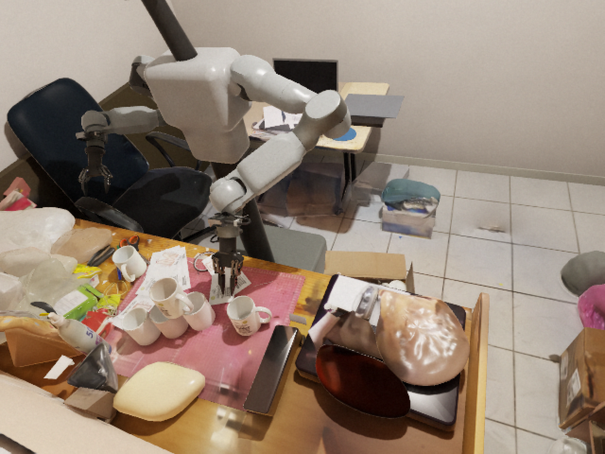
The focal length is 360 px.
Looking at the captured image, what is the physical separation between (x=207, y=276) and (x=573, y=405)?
1.487 meters

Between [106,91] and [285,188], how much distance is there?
1330 millimetres

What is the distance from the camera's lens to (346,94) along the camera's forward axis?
208.7 centimetres

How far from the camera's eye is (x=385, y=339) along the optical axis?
3.095ft

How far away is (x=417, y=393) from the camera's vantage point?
0.871 m

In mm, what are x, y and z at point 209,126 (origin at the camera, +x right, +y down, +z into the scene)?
(-321, -347, 1228)

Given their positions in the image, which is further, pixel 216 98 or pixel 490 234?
pixel 490 234

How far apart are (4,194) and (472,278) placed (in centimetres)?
242.5

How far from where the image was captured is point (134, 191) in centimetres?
213.0

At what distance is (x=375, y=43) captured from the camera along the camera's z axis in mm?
2214

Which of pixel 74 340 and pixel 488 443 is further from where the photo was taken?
pixel 488 443

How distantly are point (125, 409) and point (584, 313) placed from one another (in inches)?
78.02

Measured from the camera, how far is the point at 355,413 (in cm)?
90.3

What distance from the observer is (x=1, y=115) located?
1.676 metres

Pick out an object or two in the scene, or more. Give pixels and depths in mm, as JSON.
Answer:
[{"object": "white mug", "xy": [250, 323], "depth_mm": 1052}, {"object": "dark red oval case", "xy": [373, 392], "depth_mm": 852}]

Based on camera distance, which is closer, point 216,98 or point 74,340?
point 74,340

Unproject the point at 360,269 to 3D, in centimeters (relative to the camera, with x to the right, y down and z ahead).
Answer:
(29.0, 21.0, 178.0)

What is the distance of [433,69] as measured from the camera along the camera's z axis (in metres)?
2.204
